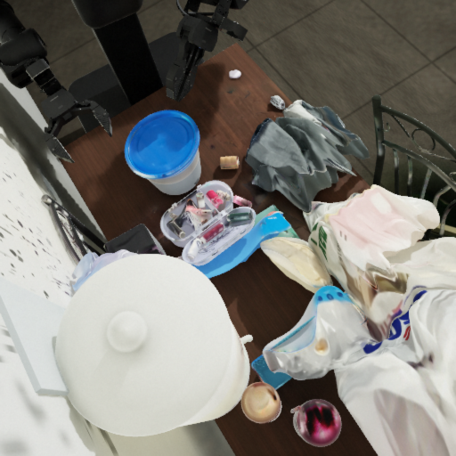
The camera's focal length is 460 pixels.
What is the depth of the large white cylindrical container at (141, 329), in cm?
55.3
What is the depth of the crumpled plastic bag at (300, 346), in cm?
93.3
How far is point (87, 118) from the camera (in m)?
1.90
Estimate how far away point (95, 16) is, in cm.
123.2
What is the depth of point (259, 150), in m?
1.17
